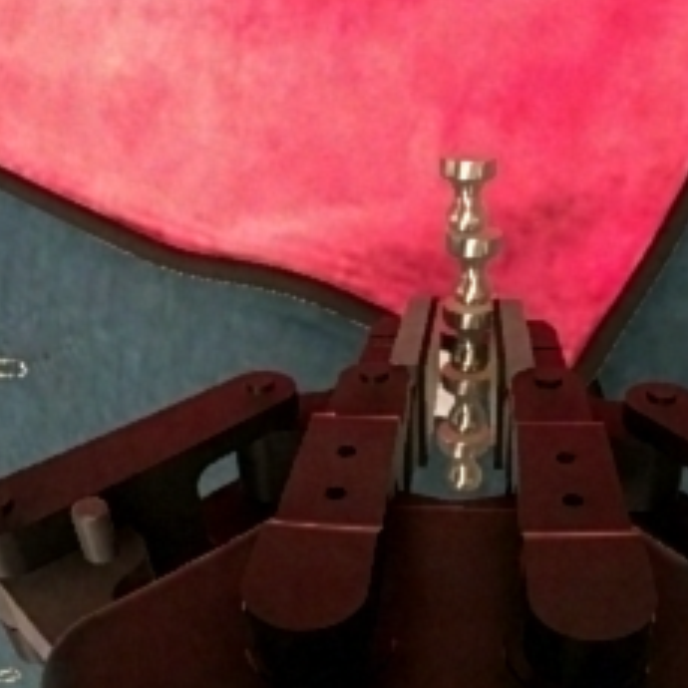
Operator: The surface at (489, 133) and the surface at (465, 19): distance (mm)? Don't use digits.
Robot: Thirty-three millimetres
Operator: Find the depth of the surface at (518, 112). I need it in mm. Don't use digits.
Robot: One hundred eighty-six millimetres
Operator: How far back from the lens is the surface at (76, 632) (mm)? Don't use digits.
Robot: Seventy millimetres
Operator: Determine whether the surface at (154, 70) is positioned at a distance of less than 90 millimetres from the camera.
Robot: No
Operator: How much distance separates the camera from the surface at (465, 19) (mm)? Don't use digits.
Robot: One hundred seventy-nine millimetres
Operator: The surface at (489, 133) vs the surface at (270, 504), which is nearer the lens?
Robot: The surface at (270, 504)
